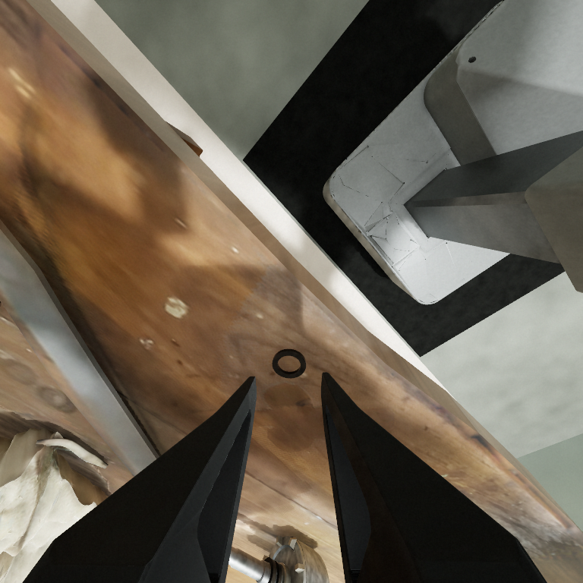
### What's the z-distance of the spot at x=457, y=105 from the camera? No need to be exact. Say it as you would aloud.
forty-one centimetres

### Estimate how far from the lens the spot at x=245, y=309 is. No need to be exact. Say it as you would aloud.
eleven centimetres

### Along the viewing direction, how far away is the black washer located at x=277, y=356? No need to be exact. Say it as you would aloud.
twelve centimetres

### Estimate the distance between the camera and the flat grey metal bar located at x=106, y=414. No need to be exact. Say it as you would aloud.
fourteen centimetres

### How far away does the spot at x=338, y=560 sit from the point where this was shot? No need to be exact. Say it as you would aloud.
twenty-one centimetres

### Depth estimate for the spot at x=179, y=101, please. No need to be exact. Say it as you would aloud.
seventy centimetres

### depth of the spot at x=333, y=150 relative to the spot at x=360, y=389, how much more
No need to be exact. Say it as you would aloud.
fifty-nine centimetres

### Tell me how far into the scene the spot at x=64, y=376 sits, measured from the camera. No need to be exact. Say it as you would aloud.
thirteen centimetres

